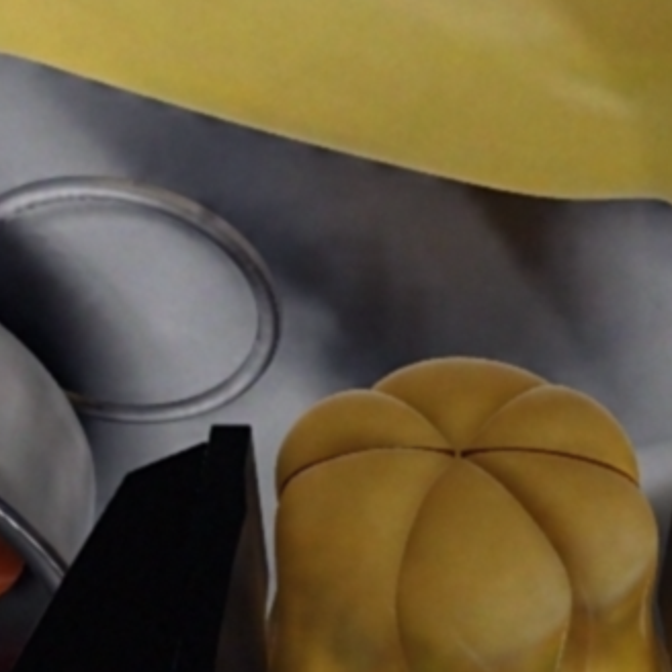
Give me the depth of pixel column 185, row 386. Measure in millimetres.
174 mm
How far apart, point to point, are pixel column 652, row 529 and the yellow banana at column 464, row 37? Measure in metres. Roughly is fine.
0.05 m
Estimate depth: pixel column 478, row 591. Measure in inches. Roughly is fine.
4 in
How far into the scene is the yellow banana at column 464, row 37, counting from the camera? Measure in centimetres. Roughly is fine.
10 cm
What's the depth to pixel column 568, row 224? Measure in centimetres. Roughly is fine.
15 cm
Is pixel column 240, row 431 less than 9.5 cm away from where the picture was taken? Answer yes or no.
No
